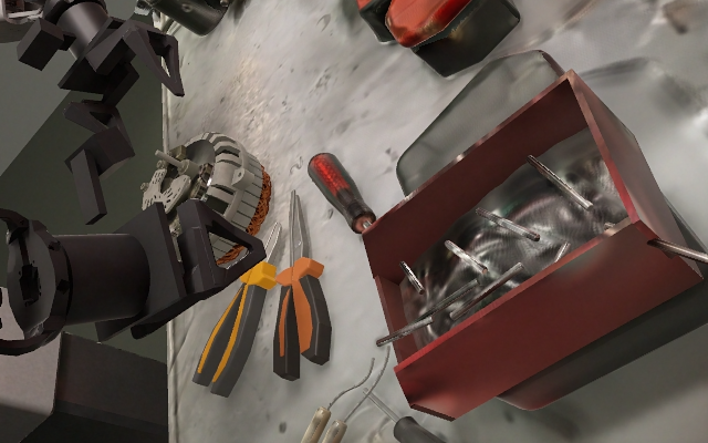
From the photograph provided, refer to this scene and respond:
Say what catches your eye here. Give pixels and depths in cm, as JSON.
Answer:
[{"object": "loose bolt", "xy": [555, 179], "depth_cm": 33.1}]

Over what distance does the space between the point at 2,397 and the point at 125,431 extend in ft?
0.620

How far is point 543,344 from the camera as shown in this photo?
335 millimetres

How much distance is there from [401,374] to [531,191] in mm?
114

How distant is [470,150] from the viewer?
354 millimetres

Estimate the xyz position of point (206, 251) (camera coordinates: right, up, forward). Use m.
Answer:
(-0.098, -0.020, 0.456)

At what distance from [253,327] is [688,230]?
387mm

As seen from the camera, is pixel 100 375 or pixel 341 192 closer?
pixel 341 192

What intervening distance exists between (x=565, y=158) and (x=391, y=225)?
0.327ft

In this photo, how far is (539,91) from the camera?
0.435 m

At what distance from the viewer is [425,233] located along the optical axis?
0.393 metres

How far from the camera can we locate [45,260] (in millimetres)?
404

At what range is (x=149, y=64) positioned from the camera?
712mm

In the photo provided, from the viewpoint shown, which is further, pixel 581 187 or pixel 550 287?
pixel 581 187

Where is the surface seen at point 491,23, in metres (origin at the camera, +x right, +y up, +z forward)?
(0.107, 0.153, 0.532)

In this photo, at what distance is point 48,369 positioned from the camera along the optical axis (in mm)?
868

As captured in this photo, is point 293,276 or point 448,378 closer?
point 448,378

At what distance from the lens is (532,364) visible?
347 mm
